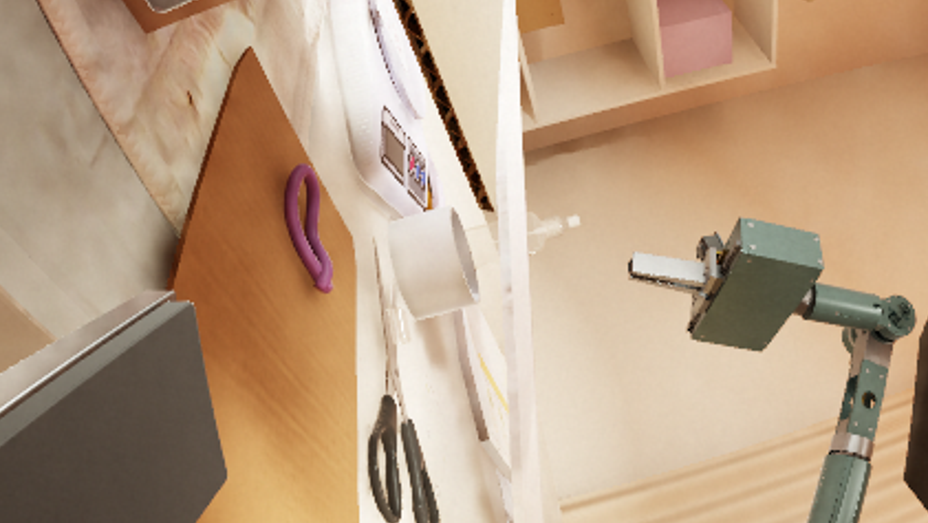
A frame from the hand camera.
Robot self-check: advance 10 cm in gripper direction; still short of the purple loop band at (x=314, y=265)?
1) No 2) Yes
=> 2)
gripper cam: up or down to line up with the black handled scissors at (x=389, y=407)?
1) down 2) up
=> 1)
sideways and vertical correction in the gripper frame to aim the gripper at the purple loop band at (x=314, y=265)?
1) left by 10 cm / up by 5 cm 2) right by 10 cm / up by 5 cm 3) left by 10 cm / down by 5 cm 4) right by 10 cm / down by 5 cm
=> 3)
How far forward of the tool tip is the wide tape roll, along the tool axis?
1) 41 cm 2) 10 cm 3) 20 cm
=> 1)
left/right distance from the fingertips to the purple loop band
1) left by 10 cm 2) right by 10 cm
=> 1)
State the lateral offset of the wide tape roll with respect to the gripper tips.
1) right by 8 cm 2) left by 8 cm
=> 2)
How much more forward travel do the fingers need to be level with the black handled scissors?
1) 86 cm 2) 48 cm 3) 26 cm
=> 3)
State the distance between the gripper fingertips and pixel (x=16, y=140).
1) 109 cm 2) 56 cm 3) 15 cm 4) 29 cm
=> 3)
